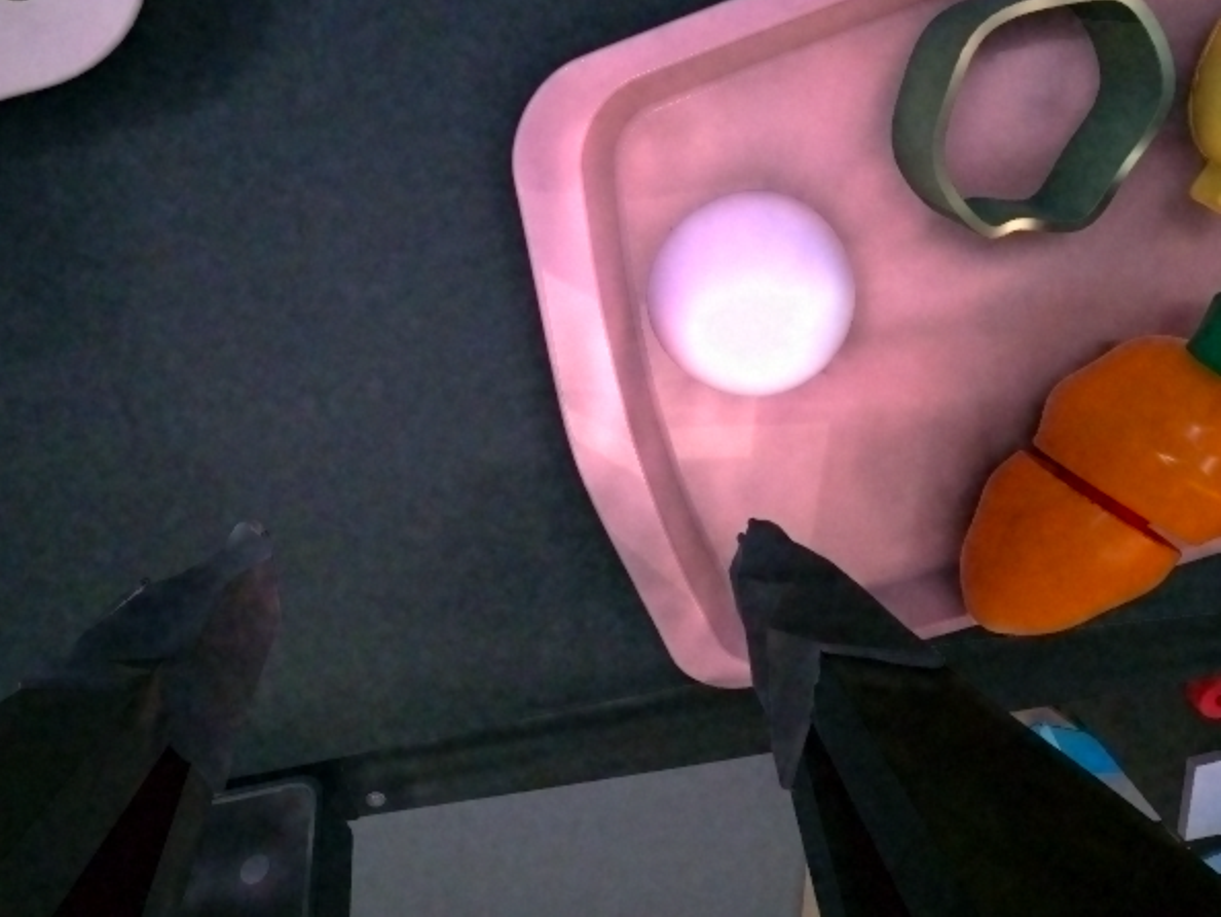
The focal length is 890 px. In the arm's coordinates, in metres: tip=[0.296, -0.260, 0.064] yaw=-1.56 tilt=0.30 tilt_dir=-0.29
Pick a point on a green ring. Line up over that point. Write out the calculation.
Green ring: pixel (950, 35)
Going straight down, the gripper lands at: (492, 324)
Error right in the picture ≈ 0.080 m
Error up in the picture ≈ 0.054 m
Picture right, in the arm's axes = (cos(yaw), sin(yaw)) = (cos(-1.56), sin(-1.56)) = (0.011, -1.000)
Picture up, in the arm's axes = (-sin(yaw), cos(yaw)) = (1.000, 0.011)
Move = error right * picture right + error up * picture up = 0.080 * (0.011, -1.000) + 0.054 * (1.000, 0.011) = (0.055, -0.079) m
Goal = tip + move = (0.296, -0.260) + (0.055, -0.079) = (0.351, -0.339) m
Distance to move = sqrt(0.055^2 + (-0.079)^2) = 0.096 m
Already lined up (within 0.02 m)? 0.096 >= 0.02, so no
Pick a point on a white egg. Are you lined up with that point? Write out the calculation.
White egg: pixel (790, 288)
Going straight down, the gripper lands at: (492, 324)
Error right in the picture ≈ 0.051 m
Error up in the picture ≈ 0.015 m
Picture right, in the arm's axes = (cos(yaw), sin(yaw)) = (cos(-1.56), sin(-1.56)) = (0.011, -1.000)
Picture up, in the arm's axes = (-sin(yaw), cos(yaw)) = (1.000, 0.011)
Move = error right * picture right + error up * picture up = 0.051 * (0.011, -1.000) + 0.015 * (1.000, 0.011) = (0.016, -0.051) m
Goal = tip + move = (0.296, -0.260) + (0.016, -0.051) = (0.312, -0.311) m
Distance to move = sqrt(0.016^2 + (-0.051)^2) = 0.053 m
Lined up (within 0.02 m)? 0.053 >= 0.02, so no
